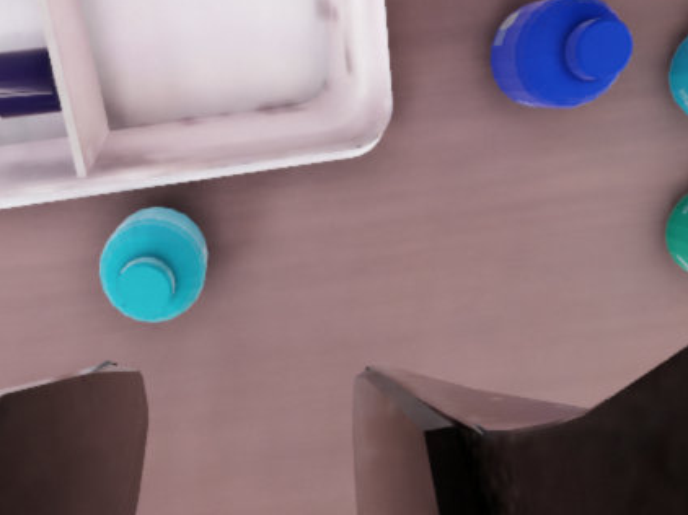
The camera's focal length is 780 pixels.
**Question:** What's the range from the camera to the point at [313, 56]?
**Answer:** About 8.1 in from the camera.

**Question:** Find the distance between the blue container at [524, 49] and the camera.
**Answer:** Roughly 7.5 in.

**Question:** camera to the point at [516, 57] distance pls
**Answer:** Maybe 7.7 in.

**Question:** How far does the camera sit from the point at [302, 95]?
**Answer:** It's roughly 8.1 in from the lens.

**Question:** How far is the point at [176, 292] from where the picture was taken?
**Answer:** About 7.3 in.

